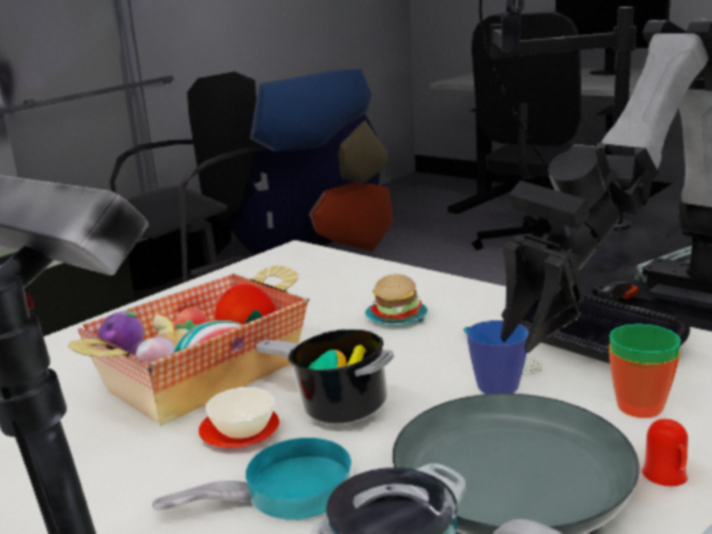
the cream bowl near (x=226, y=406) distance from the surface at (x=106, y=318) ... 205 mm
closest between the green cup near (x=665, y=342) and the toy hamburger near (x=394, y=297) ... the green cup
the cream bowl near (x=226, y=406) camera range ... 993 mm
camera range to the teal frying pan near (x=285, y=491) ... 854 mm
nearer item, the surface at (x=322, y=343) vs the teal pot near (x=457, y=490) ... the teal pot near (x=457, y=490)
est. distance the black pot near (x=345, y=403) to the teal pot near (x=457, y=490) ... 262 mm
the surface at (x=198, y=322) observed depth ... 1130 mm
